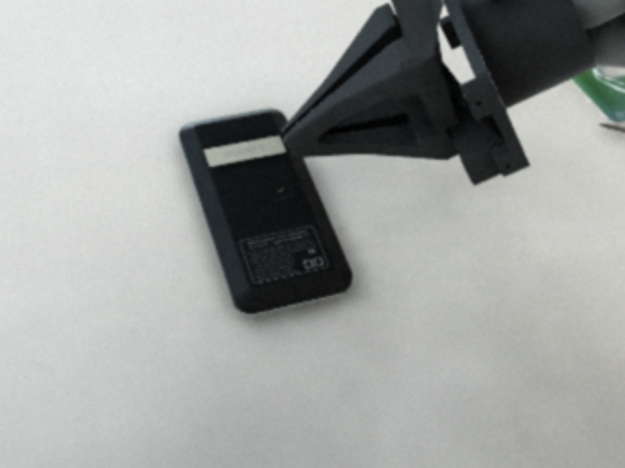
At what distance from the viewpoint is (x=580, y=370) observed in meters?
0.460

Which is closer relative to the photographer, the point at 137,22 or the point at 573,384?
the point at 573,384

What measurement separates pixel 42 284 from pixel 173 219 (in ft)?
0.232

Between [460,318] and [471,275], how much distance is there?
0.027 m

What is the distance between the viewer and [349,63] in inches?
18.49

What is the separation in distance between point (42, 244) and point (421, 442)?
0.207 metres

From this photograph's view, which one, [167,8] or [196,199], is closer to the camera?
[196,199]

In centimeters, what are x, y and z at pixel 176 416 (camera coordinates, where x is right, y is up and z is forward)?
(-5.8, -7.9, 43.9)

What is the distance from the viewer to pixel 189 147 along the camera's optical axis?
532 millimetres

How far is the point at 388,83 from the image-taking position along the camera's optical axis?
1.467ft

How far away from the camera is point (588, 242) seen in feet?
1.674

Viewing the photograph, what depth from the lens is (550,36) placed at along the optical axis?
0.439 m

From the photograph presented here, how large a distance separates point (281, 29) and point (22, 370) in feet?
0.871

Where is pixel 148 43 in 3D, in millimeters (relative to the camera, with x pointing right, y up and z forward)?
(-95, 111, 598)

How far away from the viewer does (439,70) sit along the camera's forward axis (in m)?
0.443

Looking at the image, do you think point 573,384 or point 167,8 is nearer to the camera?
point 573,384

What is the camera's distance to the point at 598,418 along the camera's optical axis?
1.455 ft
